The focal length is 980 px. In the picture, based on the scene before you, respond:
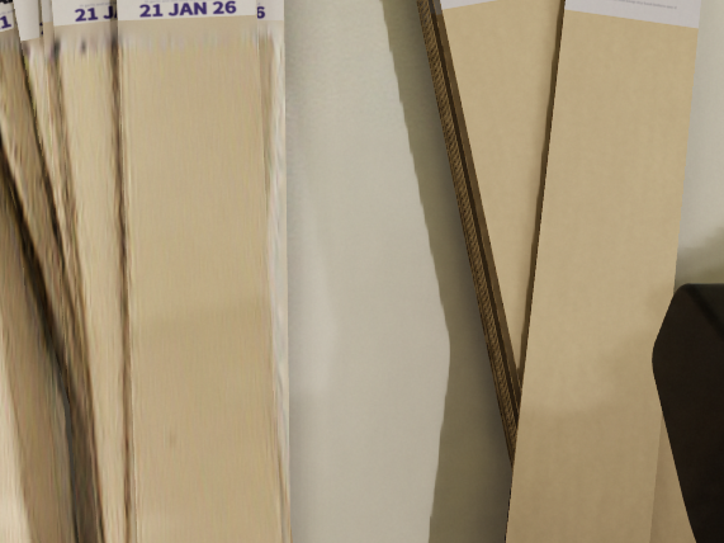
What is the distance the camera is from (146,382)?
31.3cm

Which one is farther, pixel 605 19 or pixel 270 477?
pixel 605 19

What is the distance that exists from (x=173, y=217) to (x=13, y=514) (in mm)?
113

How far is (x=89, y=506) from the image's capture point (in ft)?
1.038

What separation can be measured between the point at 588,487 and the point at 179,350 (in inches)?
5.45

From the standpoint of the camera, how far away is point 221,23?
316mm

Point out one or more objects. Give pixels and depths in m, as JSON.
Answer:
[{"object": "fanned card strips", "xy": [217, 237], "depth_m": 0.316}, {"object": "long beige strip", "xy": [618, 192], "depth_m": 0.339}]

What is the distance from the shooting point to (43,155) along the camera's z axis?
318 millimetres

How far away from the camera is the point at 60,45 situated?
31.4cm

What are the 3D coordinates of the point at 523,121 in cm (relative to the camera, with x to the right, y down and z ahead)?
(5.3, -5.1, 33.9)

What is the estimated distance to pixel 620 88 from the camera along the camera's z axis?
0.341 m

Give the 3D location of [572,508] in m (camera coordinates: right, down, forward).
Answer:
(0.066, 0.075, 0.331)

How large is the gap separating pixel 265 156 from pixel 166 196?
0.040 meters

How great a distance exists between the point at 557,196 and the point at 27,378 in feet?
0.617

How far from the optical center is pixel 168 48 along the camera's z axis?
0.314 m

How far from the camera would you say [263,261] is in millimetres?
318
